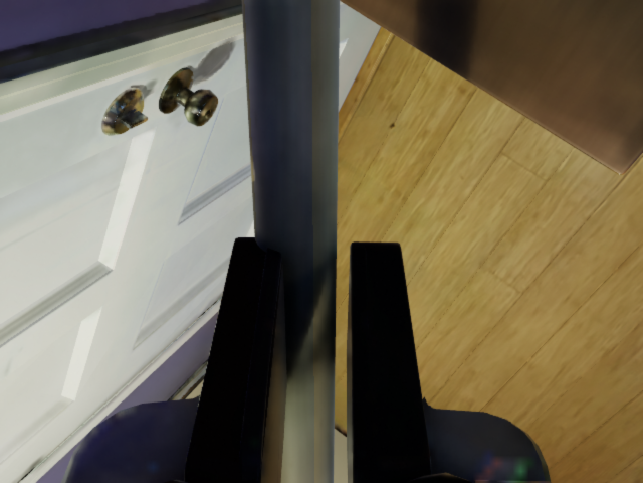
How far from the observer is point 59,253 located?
0.925 m

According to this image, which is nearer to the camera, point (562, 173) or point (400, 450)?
point (400, 450)

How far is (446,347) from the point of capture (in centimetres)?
200.4

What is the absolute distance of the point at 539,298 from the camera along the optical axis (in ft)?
5.900

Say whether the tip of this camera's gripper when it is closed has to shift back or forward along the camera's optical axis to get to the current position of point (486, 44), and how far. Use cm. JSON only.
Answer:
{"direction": "forward", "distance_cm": 3.7}

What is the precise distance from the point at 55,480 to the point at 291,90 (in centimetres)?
172.1

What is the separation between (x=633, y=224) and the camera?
5.260ft

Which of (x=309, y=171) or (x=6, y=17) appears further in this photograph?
(x=6, y=17)

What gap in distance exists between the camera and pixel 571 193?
1.635 metres

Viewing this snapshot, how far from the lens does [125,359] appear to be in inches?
56.45

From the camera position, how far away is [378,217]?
6.251 ft

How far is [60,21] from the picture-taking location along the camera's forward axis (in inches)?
24.54

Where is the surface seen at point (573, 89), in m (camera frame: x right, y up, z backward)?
(0.049, 0.030, -0.128)

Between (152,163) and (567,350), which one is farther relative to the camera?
(567,350)

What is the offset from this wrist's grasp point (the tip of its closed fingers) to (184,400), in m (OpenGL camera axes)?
(-0.013, -0.009, 0.026)

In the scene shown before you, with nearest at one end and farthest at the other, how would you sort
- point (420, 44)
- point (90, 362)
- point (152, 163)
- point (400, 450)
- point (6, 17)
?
point (400, 450)
point (420, 44)
point (6, 17)
point (152, 163)
point (90, 362)

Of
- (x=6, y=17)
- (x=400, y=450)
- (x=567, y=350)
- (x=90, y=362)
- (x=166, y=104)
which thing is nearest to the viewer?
(x=400, y=450)

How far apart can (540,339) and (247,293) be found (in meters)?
1.902

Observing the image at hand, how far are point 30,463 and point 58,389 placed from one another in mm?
180

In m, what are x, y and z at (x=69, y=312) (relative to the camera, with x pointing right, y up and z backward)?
(-0.395, -0.111, -1.027)

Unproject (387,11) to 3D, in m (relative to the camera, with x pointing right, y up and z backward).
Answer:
(0.014, 0.048, -0.137)

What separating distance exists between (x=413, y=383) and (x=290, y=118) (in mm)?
32

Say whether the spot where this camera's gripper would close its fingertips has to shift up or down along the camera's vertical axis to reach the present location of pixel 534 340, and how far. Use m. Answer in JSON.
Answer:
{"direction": "down", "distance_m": 0.274}

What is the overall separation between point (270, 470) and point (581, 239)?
1742mm

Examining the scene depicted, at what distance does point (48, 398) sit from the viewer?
123.0cm

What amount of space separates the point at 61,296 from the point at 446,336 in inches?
50.30

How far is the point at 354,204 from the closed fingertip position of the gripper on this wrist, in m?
1.833
